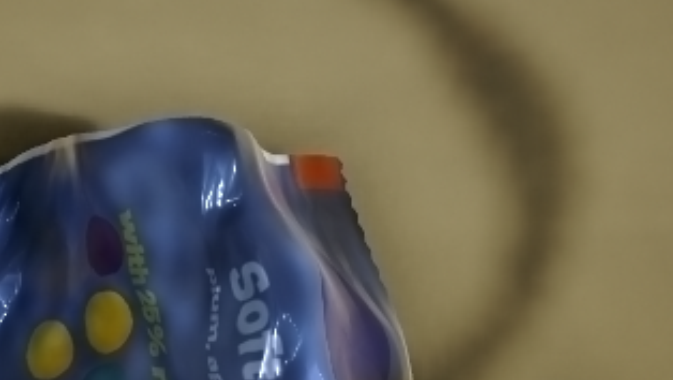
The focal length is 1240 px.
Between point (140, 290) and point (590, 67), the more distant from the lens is point (590, 67).
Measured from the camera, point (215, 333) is 117 millimetres away.
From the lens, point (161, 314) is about 118 millimetres away.
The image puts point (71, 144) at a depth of 123 millimetres.
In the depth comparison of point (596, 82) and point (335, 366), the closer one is point (335, 366).
